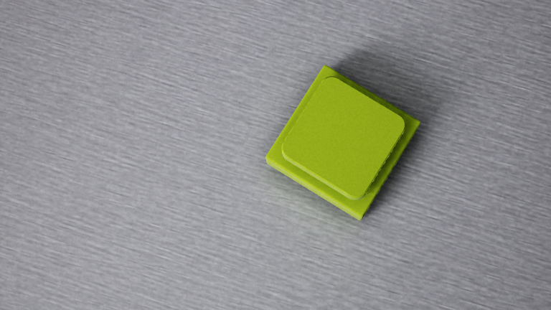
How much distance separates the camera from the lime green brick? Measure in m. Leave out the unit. 0.27
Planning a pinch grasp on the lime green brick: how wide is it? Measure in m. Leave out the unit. 0.03
